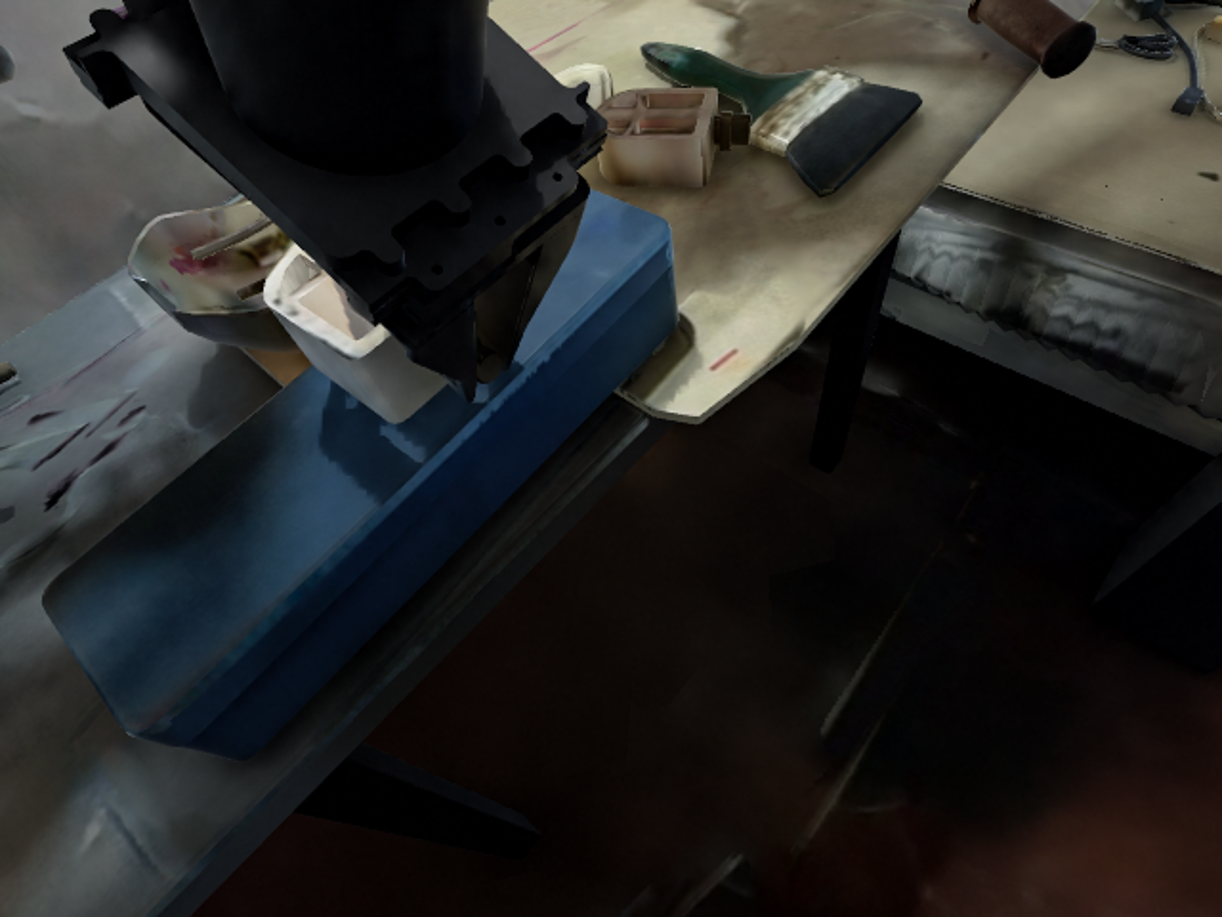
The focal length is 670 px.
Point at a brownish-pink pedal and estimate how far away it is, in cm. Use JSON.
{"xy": [692, 134], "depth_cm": 41.3}
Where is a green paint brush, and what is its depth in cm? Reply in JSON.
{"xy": [862, 113], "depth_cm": 43.1}
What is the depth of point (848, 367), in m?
0.885
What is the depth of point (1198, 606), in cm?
78.8
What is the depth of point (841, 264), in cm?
38.2
